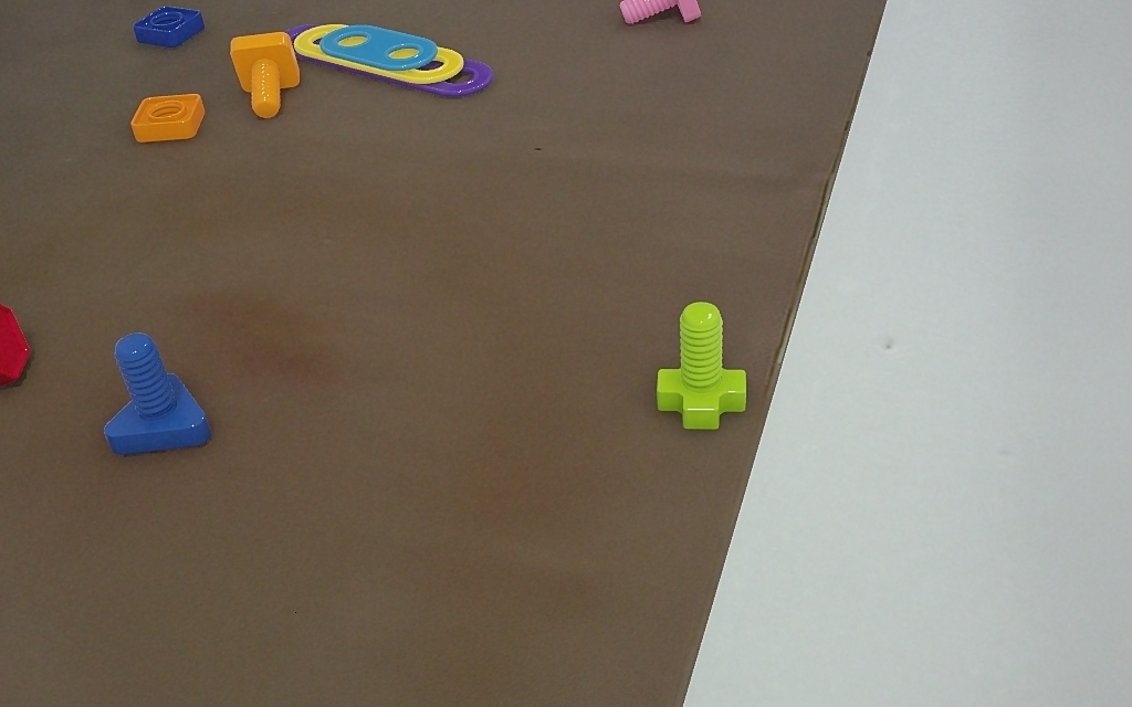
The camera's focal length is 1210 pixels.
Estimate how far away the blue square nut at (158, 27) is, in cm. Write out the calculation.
True span ~ 5.7 cm
Edge pixels: (132, 27), (204, 27)
Span in pixels = 204 - 132 = 72 px
Distance from the camera = focal length * true span / span in pixels = 1210 * 5.7 / 72 = 95.8 cm
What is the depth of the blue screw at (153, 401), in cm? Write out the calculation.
True span ~ 6.1 cm
Edge pixels: (146, 334), (159, 450)
Span in pixels = sqrt((159 - 146)**2 + (450 - 334)**2) = 117 px
Distance from the camera = focal length * true span / span in pixels = 1210 * 6.1 / 117 = 63.1 cm
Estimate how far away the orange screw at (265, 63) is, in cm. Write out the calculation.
True span ~ 5.8 cm
Edge pixels: (257, 35), (278, 108)
Span in pixels = sqrt((278 - 257)**2 + (108 - 35)**2) = 76 px
Distance from the camera = focal length * true span / span in pixels = 1210 * 5.8 / 76 = 92.3 cm
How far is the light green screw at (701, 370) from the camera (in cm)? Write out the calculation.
True span ~ 6.3 cm
Edge pixels: (701, 302), (701, 429)
Span in pixels = 429 - 302 = 127 px
Distance from the camera = focal length * true span / span in pixels = 1210 * 6.3 / 127 = 60.0 cm
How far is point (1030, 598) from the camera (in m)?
0.504
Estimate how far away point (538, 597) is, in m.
0.521
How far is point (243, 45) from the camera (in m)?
0.883
